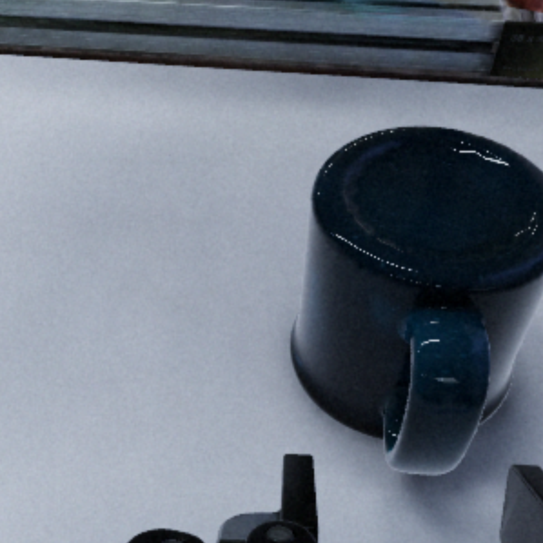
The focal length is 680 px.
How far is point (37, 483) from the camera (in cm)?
27.9
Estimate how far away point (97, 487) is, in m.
0.278
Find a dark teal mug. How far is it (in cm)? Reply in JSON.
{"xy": [460, 269], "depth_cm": 22.7}
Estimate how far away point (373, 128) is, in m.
0.439
